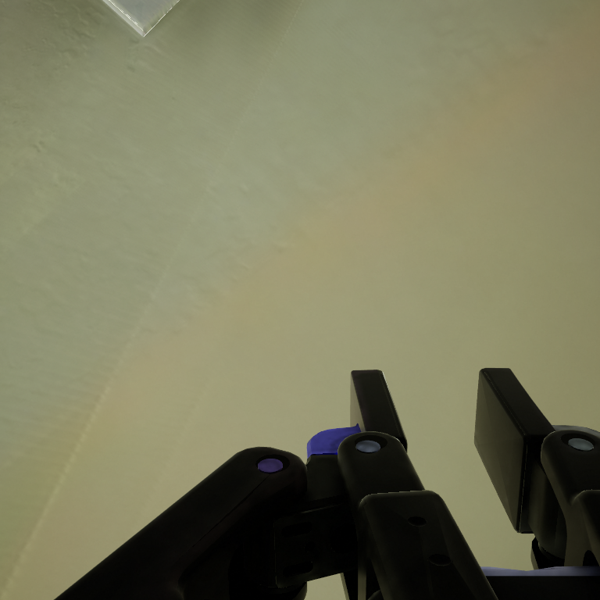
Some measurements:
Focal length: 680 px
(1) Is the surface at x=137, y=599 in excess of 2 in from the lens? Yes or no?
Solution: Yes.
(2) Estimate the distance that separates the surface at x=137, y=599 and the surface at x=506, y=491.
Solution: The distance from the surface at x=137, y=599 to the surface at x=506, y=491 is 3.4 in.
(3) Give the depth of the surface at x=379, y=471 relative to the camera.
Solution: Seen from the camera, the surface at x=379, y=471 lies at a depth of 4.5 in.
(4) The surface at x=397, y=557 — depth?
Solution: By my estimate, the surface at x=397, y=557 is 3.4 in from the camera.
